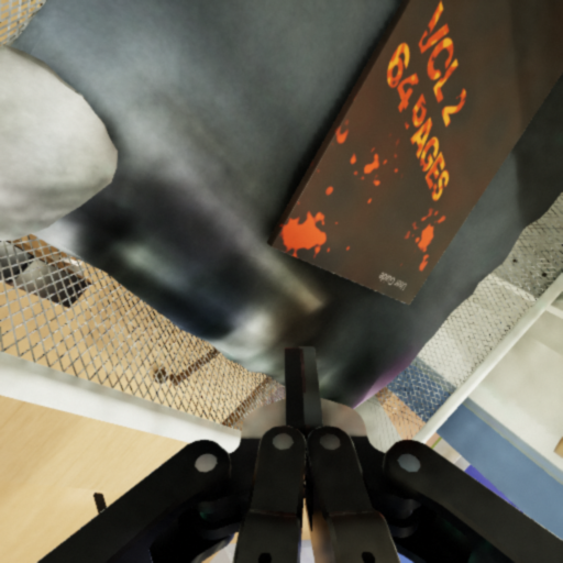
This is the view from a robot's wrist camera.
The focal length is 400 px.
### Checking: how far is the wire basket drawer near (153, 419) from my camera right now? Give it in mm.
163 mm

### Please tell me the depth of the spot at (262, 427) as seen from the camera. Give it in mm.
114 mm

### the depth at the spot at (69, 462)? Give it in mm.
1236 mm

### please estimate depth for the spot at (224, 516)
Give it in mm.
101 mm

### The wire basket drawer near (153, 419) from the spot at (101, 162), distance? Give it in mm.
100 mm

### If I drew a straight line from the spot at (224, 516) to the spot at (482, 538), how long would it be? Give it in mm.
59 mm

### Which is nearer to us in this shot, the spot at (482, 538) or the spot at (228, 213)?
the spot at (482, 538)

